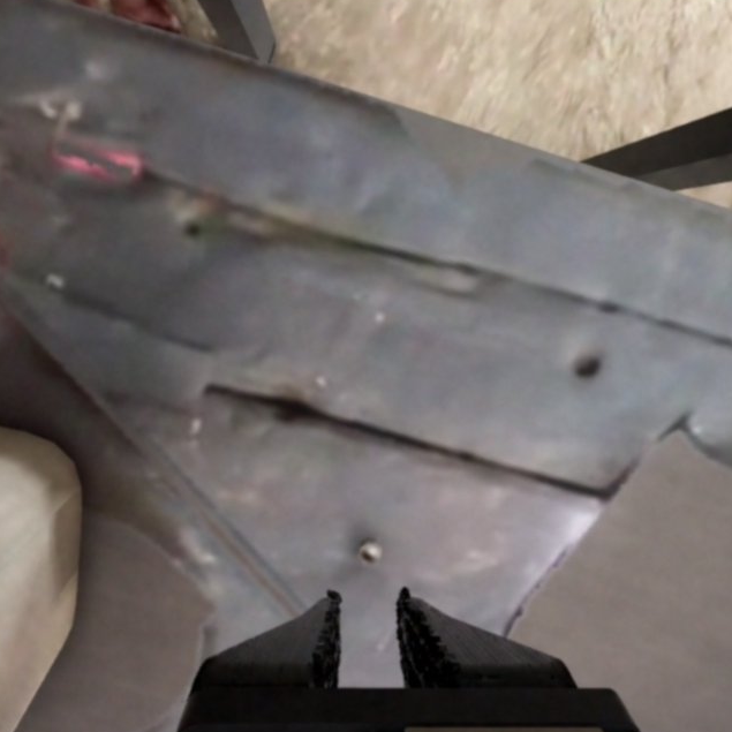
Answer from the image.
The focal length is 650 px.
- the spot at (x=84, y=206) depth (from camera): 8.0in.
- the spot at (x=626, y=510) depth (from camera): 8.9in.
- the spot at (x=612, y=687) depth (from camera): 9.4in.
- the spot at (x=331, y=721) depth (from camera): 3.8in.
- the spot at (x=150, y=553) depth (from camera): 8.8in.
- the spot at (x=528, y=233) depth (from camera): 8.2in.
